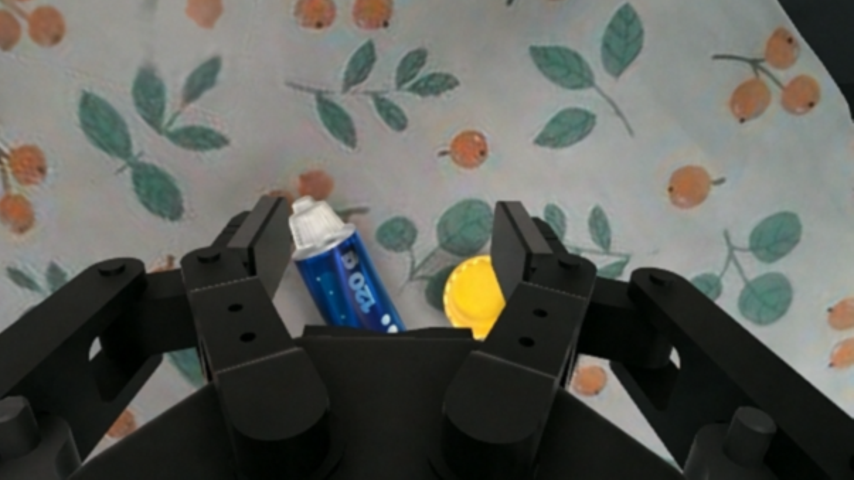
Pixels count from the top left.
Q1. Check the distance from my fingertips to point (574, 23). In centimeters, please.
A1. 17.4cm

Q2. how far left right up down to get on point (707, 23)
In centimeters, please.
A2. right 16.2cm, up 5.4cm

Q3. How much should the end effector move right or left, up or down, and forward or back to get to point (847, 354)? In centimeters, please.
A3. right 28.2cm, down 13.6cm, forward 10.6cm

Q4. Along the gripper's forward direction, how far do the fingertips have left to point (707, 23)? In centimeters, please.
A4. 13.4cm

